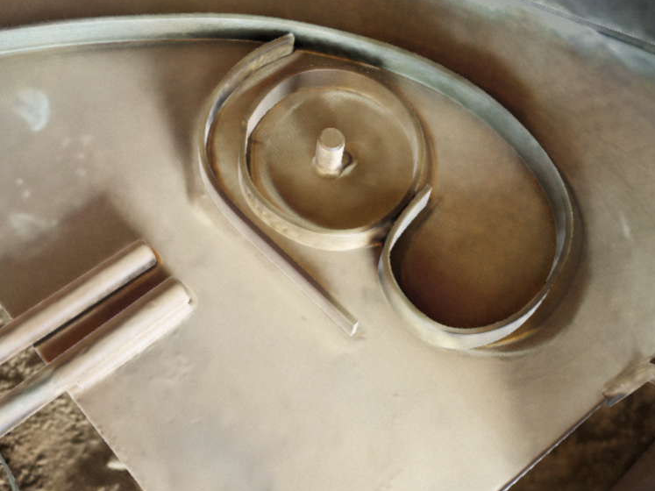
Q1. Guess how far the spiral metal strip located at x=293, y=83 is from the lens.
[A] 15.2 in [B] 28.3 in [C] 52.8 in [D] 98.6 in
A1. B

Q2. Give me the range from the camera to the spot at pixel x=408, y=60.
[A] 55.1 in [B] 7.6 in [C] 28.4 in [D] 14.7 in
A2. C

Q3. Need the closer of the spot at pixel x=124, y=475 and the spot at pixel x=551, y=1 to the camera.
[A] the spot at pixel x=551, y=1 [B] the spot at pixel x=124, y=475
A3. A

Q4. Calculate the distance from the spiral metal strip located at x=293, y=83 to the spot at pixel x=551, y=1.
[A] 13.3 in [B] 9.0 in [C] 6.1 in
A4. C

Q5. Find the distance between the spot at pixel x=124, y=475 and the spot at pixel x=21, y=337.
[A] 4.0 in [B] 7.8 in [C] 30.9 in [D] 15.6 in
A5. D

